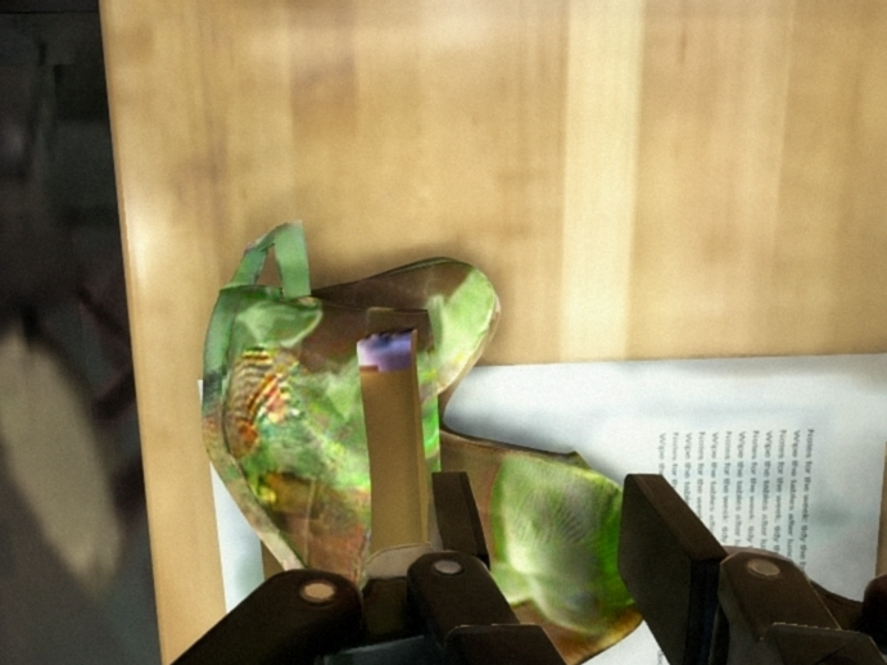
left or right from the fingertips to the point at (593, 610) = right
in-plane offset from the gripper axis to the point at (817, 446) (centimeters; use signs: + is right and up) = [14.2, -4.5]
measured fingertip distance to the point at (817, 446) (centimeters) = 21.7
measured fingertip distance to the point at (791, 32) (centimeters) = 23.1
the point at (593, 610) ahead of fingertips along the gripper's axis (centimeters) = 14.0
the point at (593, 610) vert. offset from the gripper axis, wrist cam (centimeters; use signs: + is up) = -10.5
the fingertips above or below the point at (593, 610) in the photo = above
